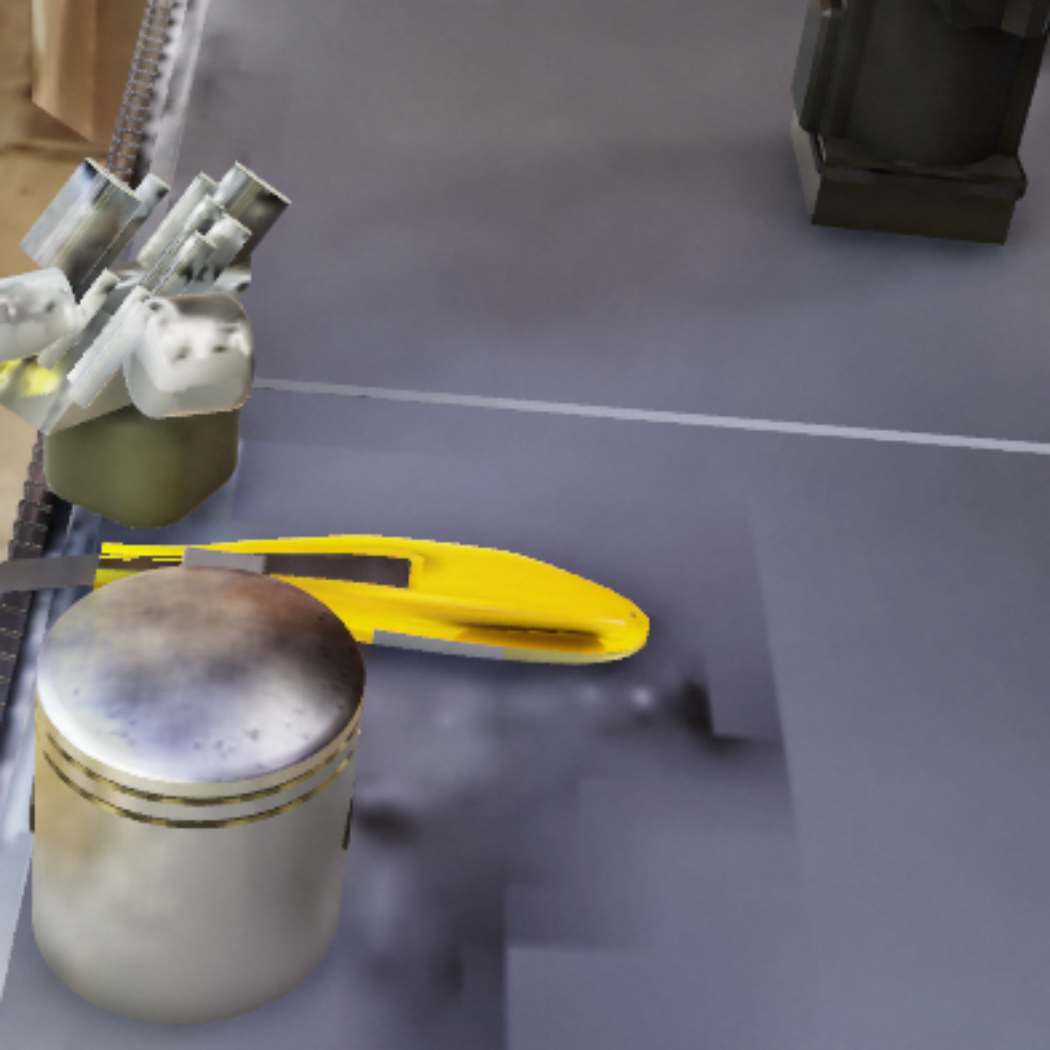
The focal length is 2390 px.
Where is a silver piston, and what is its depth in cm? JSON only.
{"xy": [145, 722], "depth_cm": 41.3}
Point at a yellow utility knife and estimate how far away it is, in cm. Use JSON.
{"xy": [455, 597], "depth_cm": 53.1}
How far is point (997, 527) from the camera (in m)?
0.62
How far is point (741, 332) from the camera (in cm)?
67.2
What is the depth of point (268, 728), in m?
0.42
